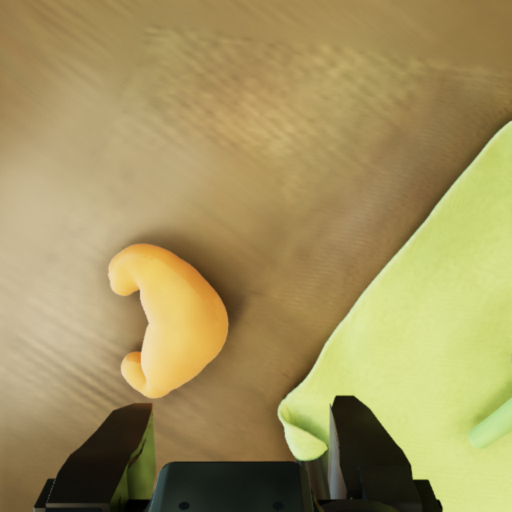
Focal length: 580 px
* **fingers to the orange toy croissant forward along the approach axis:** 50 millimeters
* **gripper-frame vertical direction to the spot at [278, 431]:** down
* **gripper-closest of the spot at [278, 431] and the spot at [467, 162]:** the spot at [278, 431]
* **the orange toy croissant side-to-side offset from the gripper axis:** left by 30 millimeters
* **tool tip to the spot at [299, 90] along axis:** 68 millimeters
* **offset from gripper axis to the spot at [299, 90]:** right by 21 millimeters; up by 96 millimeters
